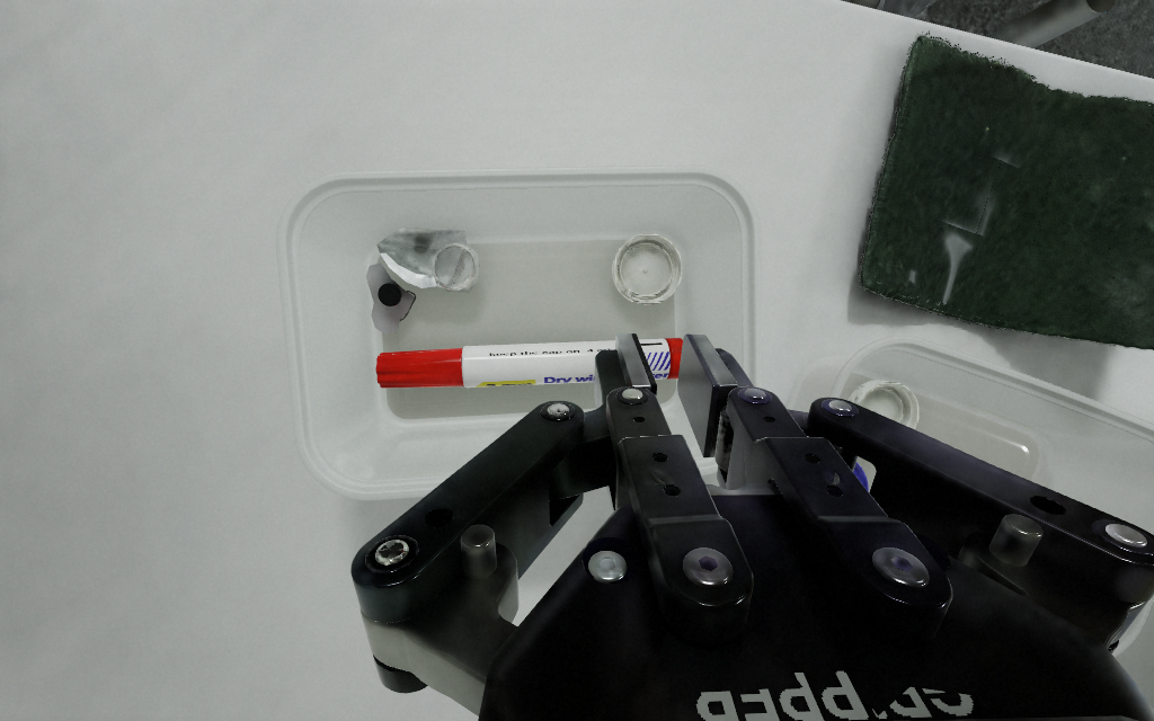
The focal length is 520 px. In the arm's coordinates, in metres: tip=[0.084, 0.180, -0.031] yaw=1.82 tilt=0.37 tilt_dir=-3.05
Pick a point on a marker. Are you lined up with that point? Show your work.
Marker: pixel (553, 356)
Going straight down, the gripper lands at: (622, 348)
Gap right in the image ≈ -0.031 m
Gap up in the image ≈ -0.003 m
Image right, in the arm's axes = (cos(yaw), sin(yaw)) = (cos(1.82), sin(1.82)) = (-0.247, 0.969)
Image up, in the arm's axes = (-sin(yaw), cos(yaw)) = (-0.969, -0.247)
Move = gap right × image right + gap up × image up = -0.031 × (-0.247, 0.969) + (-0.003) × (-0.969, -0.247) = (0.011, -0.029) m
Goal = tip + move = (0.084, 0.180) + (0.011, -0.029) = (0.095, 0.151) m
Length of the move = √(0.011² + (-0.029)²) = 0.031 m
Lined up (within 0.02 m)? 0.031 ≥ 0.02, so no
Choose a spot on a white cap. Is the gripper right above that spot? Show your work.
White cap: pixel (660, 265)
Going straight down, the gripper lands at: (622, 348)
Gap right in the image ≈ 0.021 m
Gap up in the image ≈ 0.037 m
Image right, in the arm's axes = (cos(yaw), sin(yaw)) = (cos(1.82), sin(1.82)) = (-0.247, 0.969)
Image up, in the arm's axes = (-sin(yaw), cos(yaw)) = (-0.969, -0.247)
Move = gap right × image right + gap up × image up = 0.021 × (-0.247, 0.969) + 0.037 × (-0.969, -0.247) = (-0.041, 0.011) m
Goal = tip + move = (0.084, 0.180) + (-0.041, 0.011) = (0.043, 0.191) m
Length of the move = √((-0.041)² + 0.011²) = 0.042 m
Lined up (within 0.02 m)? 0.042 ≥ 0.02, so no
